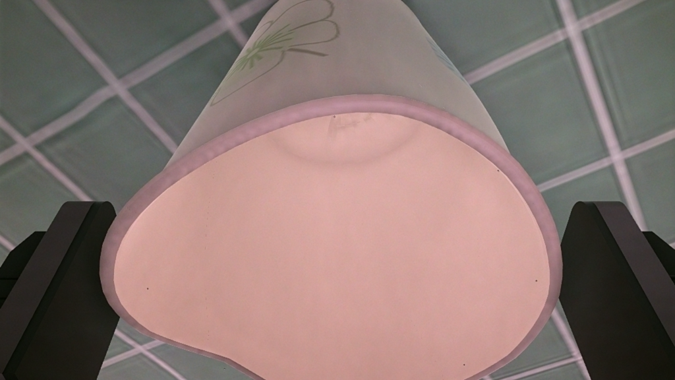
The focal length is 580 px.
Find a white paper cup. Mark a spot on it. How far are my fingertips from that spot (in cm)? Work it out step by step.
Where the fingertips would meet: pixel (343, 220), depth ≈ 11.2 cm
White paper cup: pixel (376, 254), depth ≈ 14.4 cm
Ahead = object depth − fingertip depth = 14.4 − 11.2 = 3.2 cm
Right of the fingertips ≈ 0.8 cm
Down from the fingertips ≈ 1.0 cm
Distance = √(ahead² + right² + down²) = √(3.2² + 0.8² + 1.0²) = 3.4 cm
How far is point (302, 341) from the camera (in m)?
0.127
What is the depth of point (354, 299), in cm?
13.7
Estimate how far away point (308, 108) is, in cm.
7.9
